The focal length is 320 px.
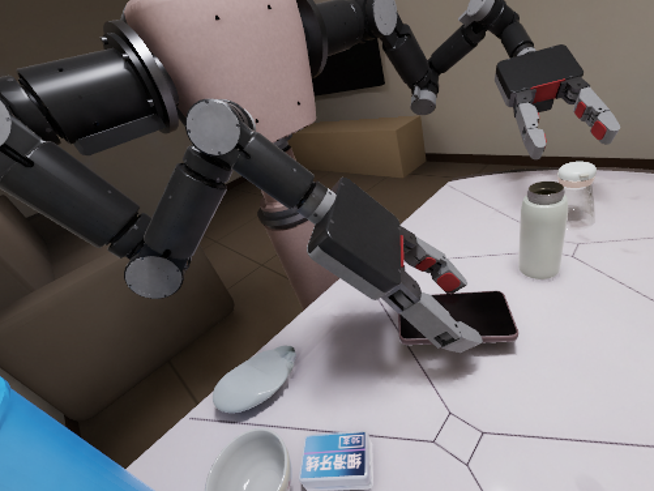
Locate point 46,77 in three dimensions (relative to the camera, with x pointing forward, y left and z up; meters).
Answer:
(0.446, 0.368, 0.220)

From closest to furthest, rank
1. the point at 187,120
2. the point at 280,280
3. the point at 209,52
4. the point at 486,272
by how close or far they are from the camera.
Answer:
the point at 187,120
the point at 209,52
the point at 486,272
the point at 280,280

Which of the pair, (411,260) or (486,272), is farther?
(486,272)

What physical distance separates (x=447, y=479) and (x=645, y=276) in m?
0.453

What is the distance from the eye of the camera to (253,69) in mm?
567

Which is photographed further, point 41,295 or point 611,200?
point 41,295

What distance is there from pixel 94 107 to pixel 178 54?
0.474 feet

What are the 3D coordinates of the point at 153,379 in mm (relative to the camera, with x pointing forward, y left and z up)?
(1694, 891, -700)

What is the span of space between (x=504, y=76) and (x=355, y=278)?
24.90 inches

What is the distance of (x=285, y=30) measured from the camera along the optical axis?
589mm

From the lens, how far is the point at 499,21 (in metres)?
0.754

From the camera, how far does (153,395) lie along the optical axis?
1603 millimetres

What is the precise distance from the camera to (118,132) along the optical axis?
0.506 metres

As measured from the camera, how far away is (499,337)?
16.84 inches

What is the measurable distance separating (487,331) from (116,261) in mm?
1598

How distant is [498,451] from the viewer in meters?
0.352

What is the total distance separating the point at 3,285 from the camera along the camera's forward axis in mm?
1415
